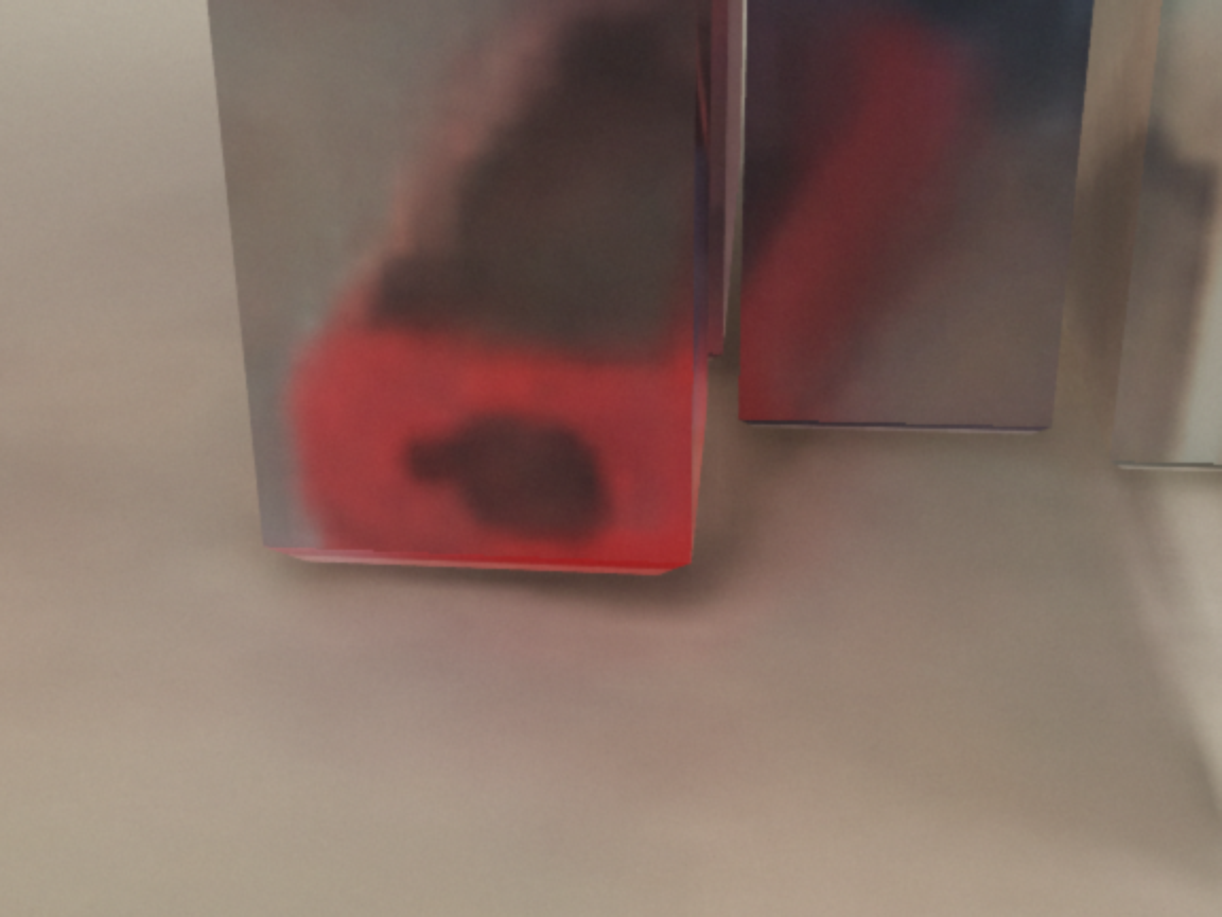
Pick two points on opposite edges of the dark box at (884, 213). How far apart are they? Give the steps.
Physical size ~ 3.9 cm
Endpoints: (742, 210), (1073, 217)
Apparent size = sqrt((1073 - 742)**2 + (217 - 210)**2) = 331 px
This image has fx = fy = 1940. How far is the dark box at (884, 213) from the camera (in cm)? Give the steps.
Distance = focal length * physical size / apparent size = 1940 * 3.9 / 331 = 22.9 cm
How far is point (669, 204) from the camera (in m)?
0.20
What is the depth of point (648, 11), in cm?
18.8
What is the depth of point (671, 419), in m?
0.21
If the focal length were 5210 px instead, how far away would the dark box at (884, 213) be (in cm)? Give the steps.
Distance = focal length * physical size / apparent size = 5210 * 3.9 / 331 = 61.4 cm
